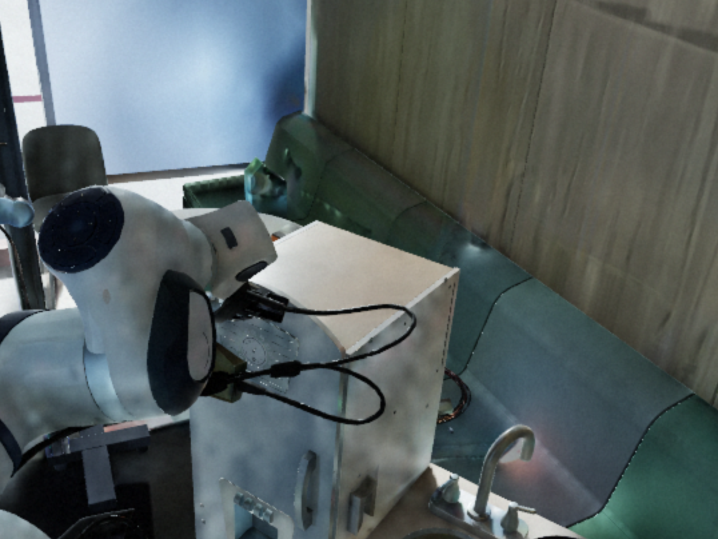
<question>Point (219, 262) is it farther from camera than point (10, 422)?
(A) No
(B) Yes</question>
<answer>(B) Yes</answer>
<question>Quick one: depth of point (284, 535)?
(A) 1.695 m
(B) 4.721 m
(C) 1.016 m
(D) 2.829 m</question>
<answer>(C) 1.016 m</answer>
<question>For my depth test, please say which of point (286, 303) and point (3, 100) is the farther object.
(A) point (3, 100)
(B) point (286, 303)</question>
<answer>(A) point (3, 100)</answer>
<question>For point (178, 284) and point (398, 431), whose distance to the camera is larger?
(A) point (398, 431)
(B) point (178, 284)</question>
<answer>(A) point (398, 431)</answer>
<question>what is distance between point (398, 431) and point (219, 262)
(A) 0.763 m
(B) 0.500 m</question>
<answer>(B) 0.500 m</answer>
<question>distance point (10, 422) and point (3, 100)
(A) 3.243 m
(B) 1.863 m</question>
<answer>(B) 1.863 m</answer>
